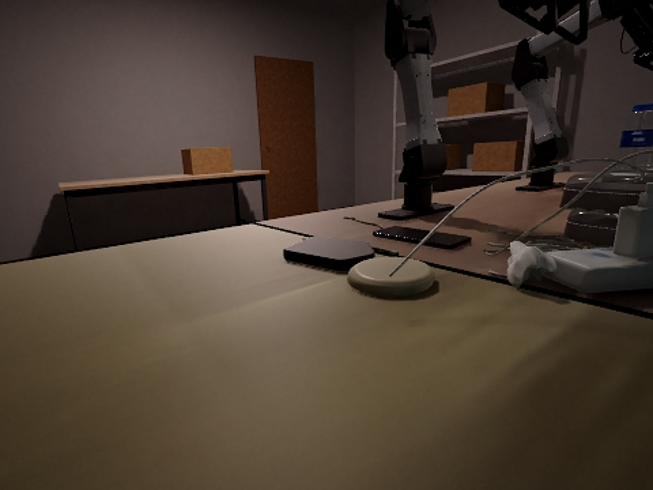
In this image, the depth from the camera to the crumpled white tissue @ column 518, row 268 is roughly 40.8 cm.
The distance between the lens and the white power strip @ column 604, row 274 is 37.5 cm.
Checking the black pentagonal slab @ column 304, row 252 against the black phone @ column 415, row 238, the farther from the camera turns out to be the black phone.
